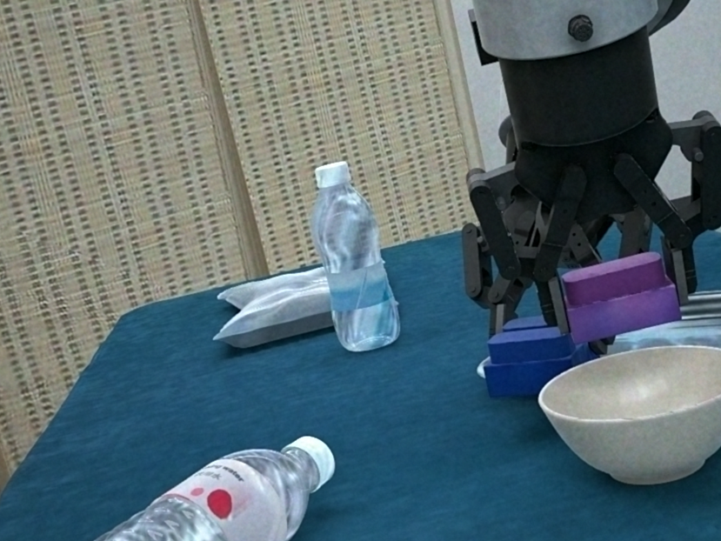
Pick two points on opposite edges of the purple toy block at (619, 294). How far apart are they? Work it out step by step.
Actual size ≈ 4.3 cm
Edges: (611, 261), (628, 332)
Size in the image = sqrt((628 - 611)^2 + (332 - 261)^2) = 73 px
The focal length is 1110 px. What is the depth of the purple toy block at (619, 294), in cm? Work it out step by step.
Distance from the camera = focal length * actual size / size in the image = 1110 * 4.3 / 73 = 65.4 cm
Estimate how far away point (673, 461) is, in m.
0.59
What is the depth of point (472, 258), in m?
0.79
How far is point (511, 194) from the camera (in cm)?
79.9
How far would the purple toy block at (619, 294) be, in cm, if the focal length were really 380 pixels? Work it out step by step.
Distance from the camera = focal length * actual size / size in the image = 380 * 4.3 / 73 = 22.4 cm
